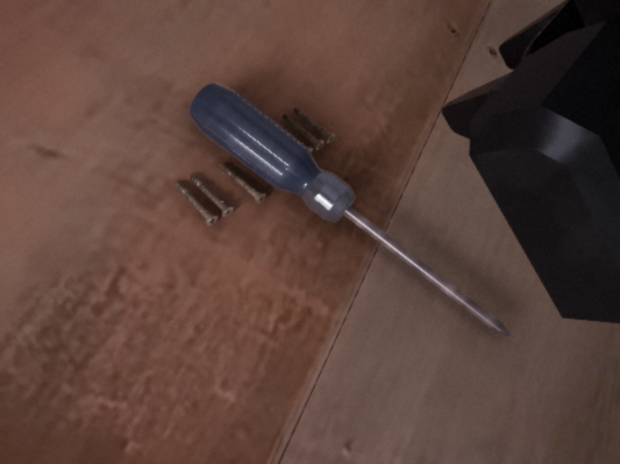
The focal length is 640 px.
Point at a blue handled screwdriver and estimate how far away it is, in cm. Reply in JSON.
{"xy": [333, 201], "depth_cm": 32.5}
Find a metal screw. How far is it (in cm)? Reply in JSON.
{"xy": [204, 188], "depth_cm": 32.7}
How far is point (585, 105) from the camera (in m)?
0.125
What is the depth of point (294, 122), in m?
0.361
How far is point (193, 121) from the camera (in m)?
0.334
